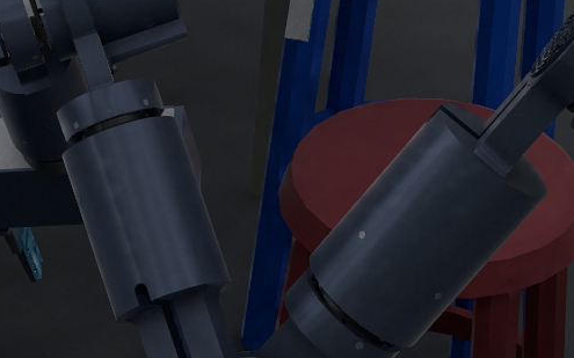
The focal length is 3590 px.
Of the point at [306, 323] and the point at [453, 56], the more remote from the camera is the point at [453, 56].
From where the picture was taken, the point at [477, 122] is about 2.1 meters away.
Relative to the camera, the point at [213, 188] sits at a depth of 4.1 meters.
